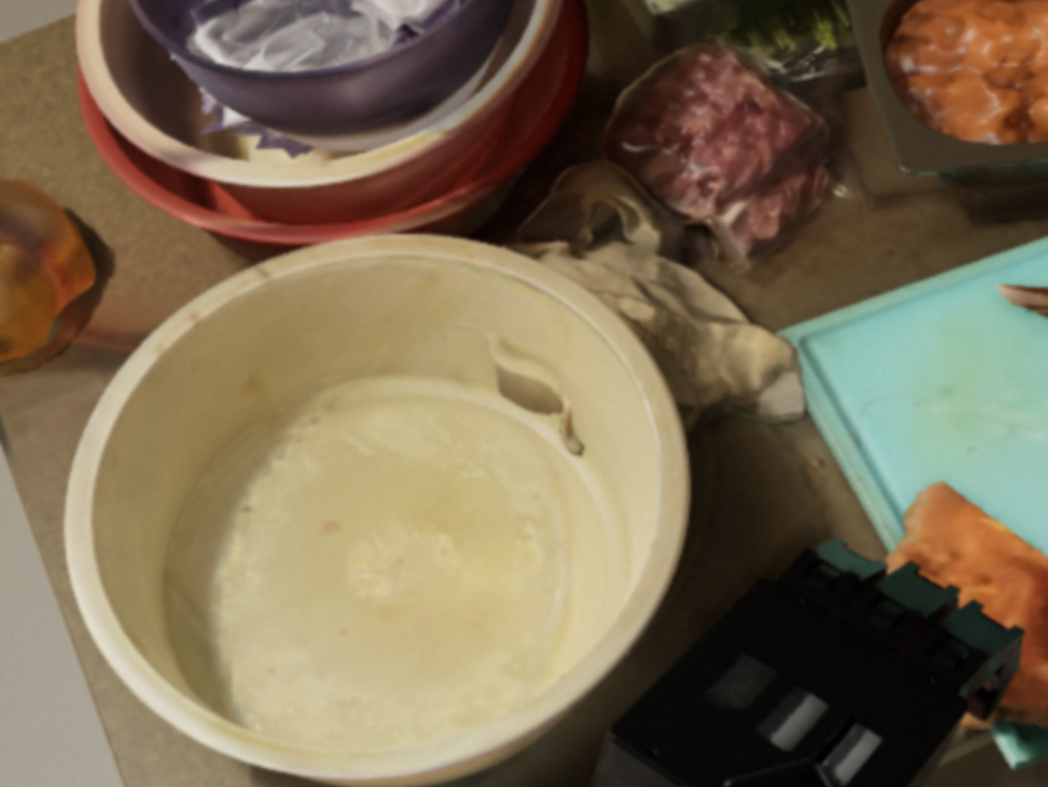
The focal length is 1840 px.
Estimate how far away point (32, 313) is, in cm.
118.3
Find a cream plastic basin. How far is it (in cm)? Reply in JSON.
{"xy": [296, 407], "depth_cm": 115.6}
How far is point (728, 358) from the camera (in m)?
1.117
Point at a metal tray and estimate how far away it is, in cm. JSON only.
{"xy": [934, 154], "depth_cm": 113.1}
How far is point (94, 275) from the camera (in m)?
1.231
